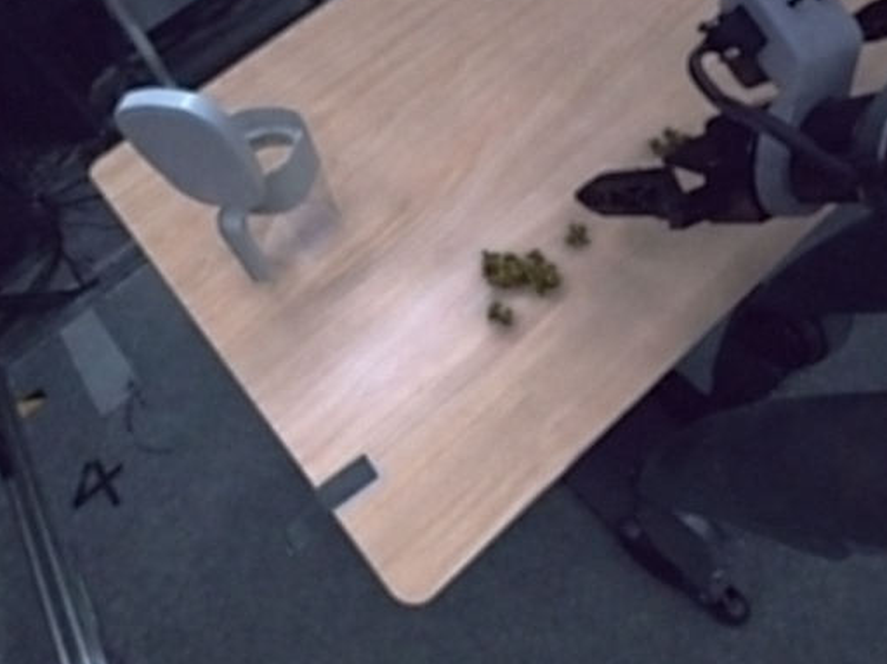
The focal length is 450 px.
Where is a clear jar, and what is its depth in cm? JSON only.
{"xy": [170, 129], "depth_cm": 25.2}
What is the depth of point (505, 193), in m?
0.394
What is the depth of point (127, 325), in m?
1.252
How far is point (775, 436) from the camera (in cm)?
29.6
